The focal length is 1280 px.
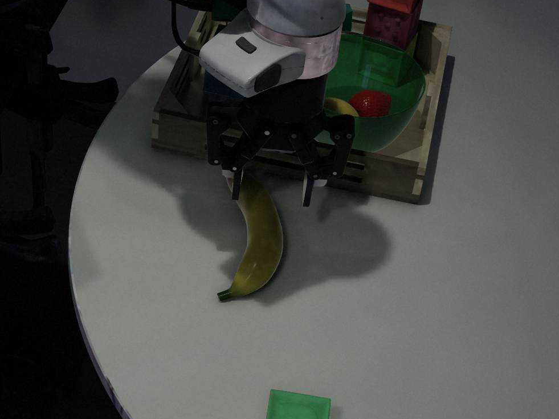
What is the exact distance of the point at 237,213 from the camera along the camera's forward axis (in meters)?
1.356

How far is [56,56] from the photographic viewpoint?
2.582m

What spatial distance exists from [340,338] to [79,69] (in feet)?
4.876

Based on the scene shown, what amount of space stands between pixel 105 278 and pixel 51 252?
0.107 metres

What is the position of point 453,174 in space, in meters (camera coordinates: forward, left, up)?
(1.440, -0.196, 0.040)

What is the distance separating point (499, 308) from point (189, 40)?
48.0cm

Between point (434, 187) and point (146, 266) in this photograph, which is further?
point (434, 187)

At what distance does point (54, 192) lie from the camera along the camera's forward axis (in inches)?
95.91

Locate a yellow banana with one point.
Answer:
[262, 261]

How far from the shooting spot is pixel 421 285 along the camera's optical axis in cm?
130.6

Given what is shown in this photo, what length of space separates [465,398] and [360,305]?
0.478 ft

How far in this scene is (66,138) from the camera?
255.4 centimetres

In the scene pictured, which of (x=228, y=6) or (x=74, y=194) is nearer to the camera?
(x=228, y=6)

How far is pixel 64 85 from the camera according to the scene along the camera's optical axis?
4.947 feet

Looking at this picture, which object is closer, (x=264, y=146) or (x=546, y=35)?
(x=264, y=146)

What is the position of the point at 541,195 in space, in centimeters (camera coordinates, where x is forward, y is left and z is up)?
(142.9, -29.3, 1.5)

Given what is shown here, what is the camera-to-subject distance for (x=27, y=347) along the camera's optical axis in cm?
215.0

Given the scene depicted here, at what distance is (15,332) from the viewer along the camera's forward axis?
2.172 meters
